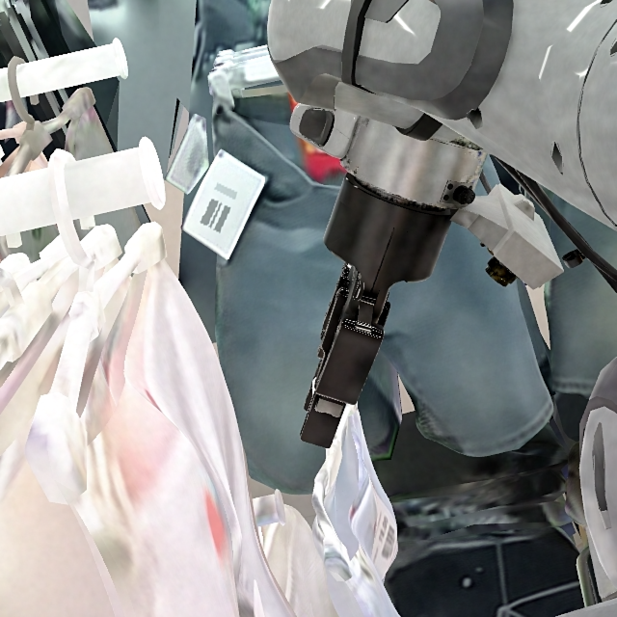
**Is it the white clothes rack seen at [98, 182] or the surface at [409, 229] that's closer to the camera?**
the white clothes rack seen at [98, 182]

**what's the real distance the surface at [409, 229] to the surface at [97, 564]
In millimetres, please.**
~495 millimeters

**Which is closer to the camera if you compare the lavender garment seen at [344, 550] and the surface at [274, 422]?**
the lavender garment seen at [344, 550]

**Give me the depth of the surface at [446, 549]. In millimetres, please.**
~2469 millimeters

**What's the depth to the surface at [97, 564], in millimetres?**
~352 millimeters

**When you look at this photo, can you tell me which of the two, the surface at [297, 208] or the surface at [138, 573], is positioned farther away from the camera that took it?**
the surface at [297, 208]

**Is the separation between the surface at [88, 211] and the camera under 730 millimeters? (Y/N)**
Y

